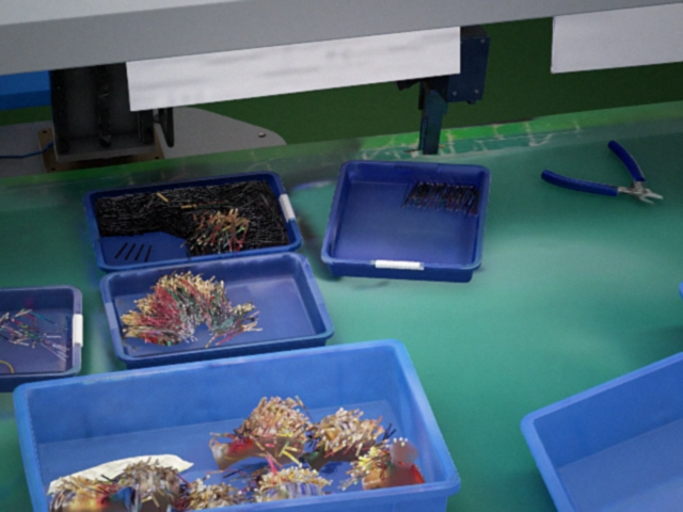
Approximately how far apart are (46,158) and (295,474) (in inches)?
53.30

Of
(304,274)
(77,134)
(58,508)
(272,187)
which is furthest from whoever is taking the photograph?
(77,134)

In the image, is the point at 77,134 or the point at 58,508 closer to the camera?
the point at 58,508

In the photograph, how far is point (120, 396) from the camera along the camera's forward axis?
2.155m

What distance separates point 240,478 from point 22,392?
0.224 metres

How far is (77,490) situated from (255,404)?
240 mm

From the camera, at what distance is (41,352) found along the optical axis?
2.291 metres

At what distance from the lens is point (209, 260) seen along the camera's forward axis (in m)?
2.393

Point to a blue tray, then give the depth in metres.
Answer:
[380,244], 2.461 metres

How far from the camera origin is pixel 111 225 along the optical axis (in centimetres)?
247.6

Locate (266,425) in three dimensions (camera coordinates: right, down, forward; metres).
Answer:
(-0.068, 0.153, 2.077)

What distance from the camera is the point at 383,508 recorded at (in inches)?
79.15

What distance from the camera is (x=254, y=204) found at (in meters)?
2.492

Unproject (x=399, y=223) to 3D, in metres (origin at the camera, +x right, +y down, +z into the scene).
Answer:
(0.063, -0.035, 2.498)

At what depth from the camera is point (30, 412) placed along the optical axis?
7.024 ft

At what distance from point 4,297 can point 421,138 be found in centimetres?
50.6

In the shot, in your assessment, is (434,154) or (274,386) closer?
(274,386)

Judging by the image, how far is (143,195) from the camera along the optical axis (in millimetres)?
2512
